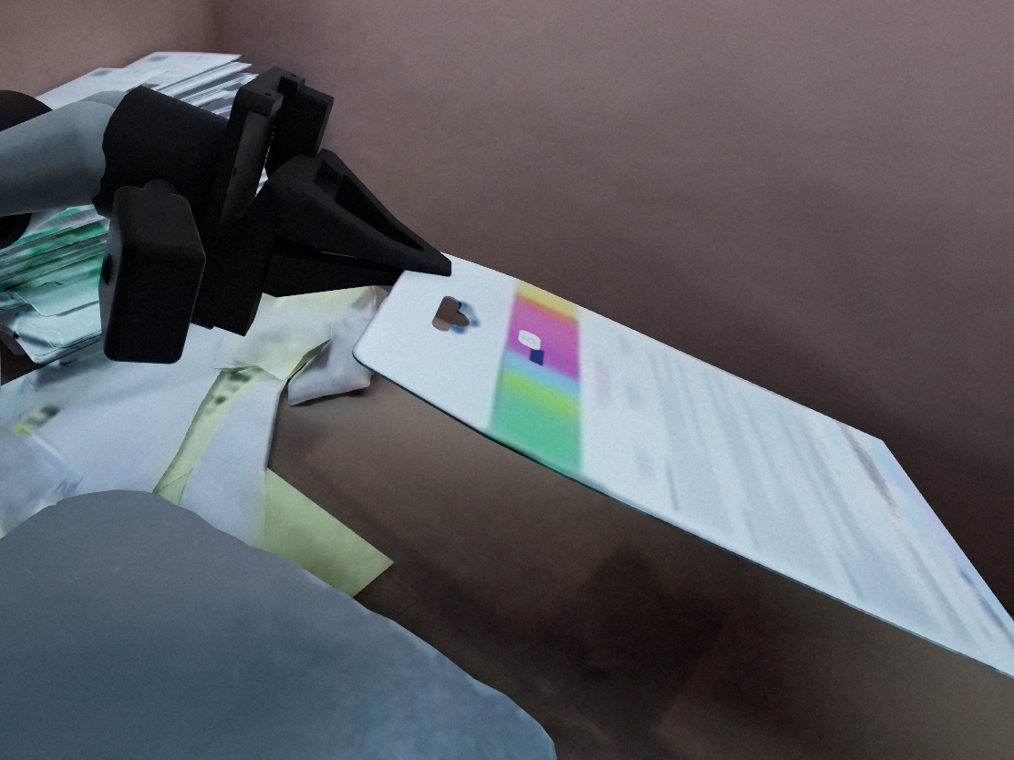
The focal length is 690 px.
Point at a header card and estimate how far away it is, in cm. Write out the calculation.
Location: (636, 386)
Edges: (379, 307), (978, 573)
Size in pixels = sqrt((978 - 379)^2 + (573 - 307)^2) = 655 px
Actual size: about 24.4 cm
Depth = focal length * actual size / size in pixels = 690 * 24.4 / 655 = 25.7 cm
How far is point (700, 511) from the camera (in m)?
0.221
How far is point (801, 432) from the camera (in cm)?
30.6
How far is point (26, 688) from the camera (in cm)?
27.1
